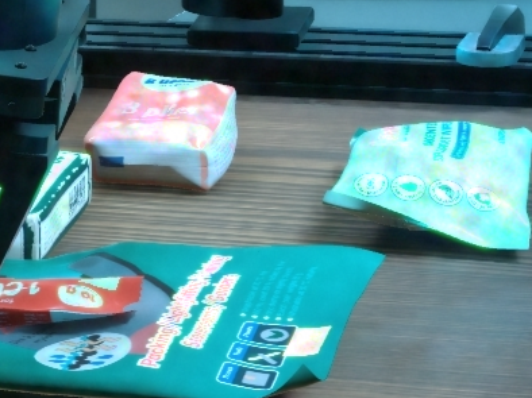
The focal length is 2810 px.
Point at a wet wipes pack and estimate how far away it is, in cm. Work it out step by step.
Pixel: (384, 167)
Endpoints: (344, 170), (527, 190)
Size in pixels = sqrt((527 - 344)^2 + (190 - 170)^2) = 184 px
True size ≈ 7.2 cm
Distance from the camera = focal length * true size / size in pixels = 2810 * 7.2 / 184 = 110.0 cm
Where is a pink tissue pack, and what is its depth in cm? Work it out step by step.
Pixel: (197, 153)
Endpoints: (93, 124), (237, 137)
Size in pixels = sqrt((237 - 93)^2 + (137 - 124)^2) = 145 px
True size ≈ 6.3 cm
Distance from the camera = focal length * true size / size in pixels = 2810 * 6.3 / 145 = 122.1 cm
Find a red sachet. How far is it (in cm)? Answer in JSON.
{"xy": [46, 304], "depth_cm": 96.7}
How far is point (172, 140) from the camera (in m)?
1.17
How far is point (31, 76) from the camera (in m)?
0.90
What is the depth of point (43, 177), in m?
0.92
